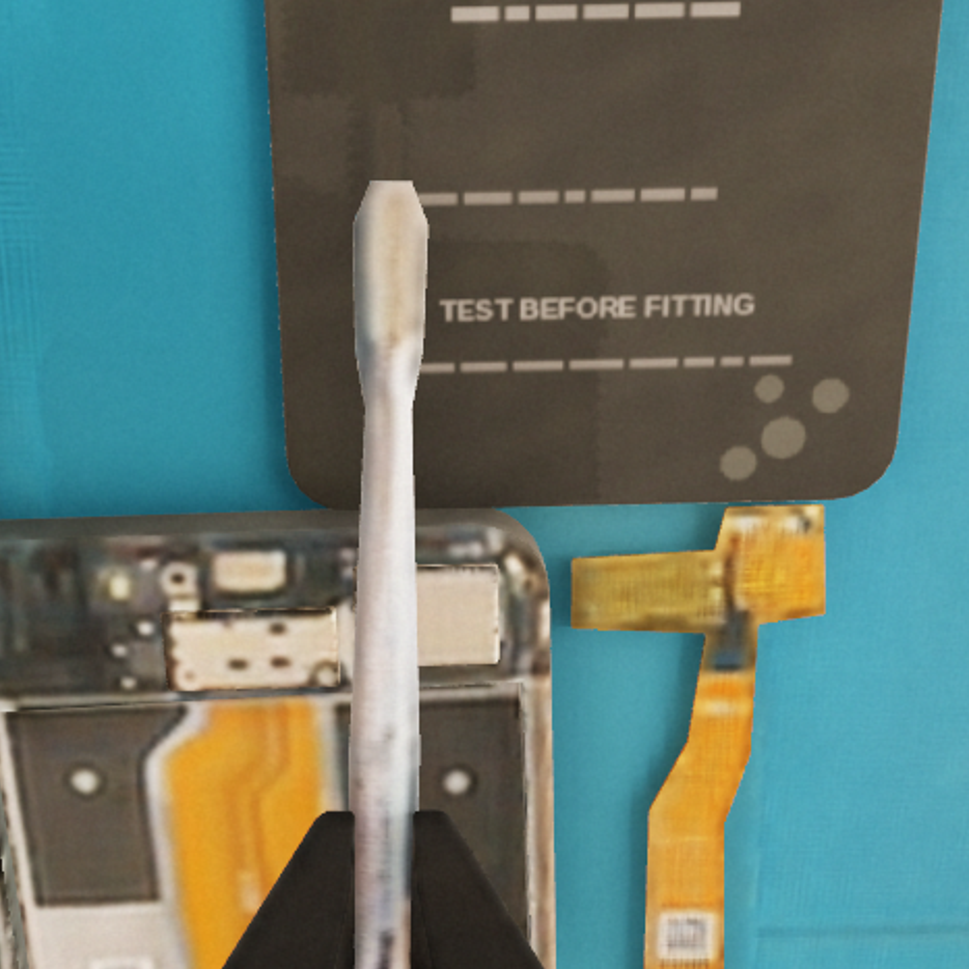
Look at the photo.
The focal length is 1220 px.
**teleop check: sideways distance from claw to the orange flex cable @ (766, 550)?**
Approximately 4.5 centimetres to the right.

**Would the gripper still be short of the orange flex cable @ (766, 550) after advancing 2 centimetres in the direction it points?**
yes

